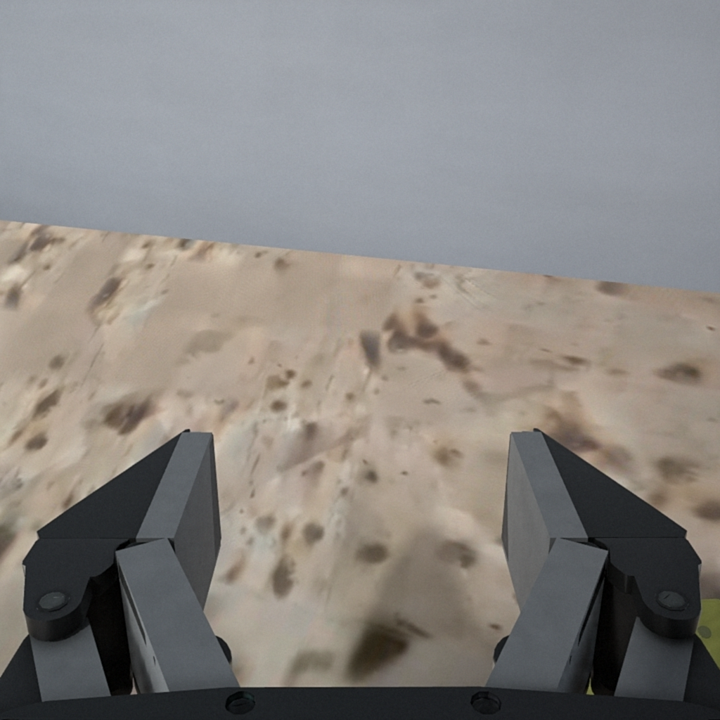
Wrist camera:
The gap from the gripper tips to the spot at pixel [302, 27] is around 21.1 centimetres.
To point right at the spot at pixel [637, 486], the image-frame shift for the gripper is down.
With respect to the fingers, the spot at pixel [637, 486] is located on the right.
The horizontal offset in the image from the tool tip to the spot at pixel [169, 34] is 7.7 centimetres left.
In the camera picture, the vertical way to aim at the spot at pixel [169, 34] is up.
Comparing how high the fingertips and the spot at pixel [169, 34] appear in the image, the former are lower.
